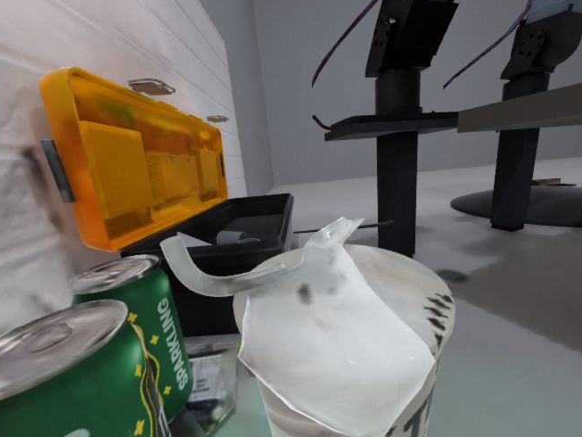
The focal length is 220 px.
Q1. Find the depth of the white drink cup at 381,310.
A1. 6.3 cm

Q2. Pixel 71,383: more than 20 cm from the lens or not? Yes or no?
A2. no

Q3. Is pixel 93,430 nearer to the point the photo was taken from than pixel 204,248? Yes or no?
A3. yes

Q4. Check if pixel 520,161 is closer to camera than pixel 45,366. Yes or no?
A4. no

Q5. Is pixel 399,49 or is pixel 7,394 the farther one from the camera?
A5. pixel 399,49

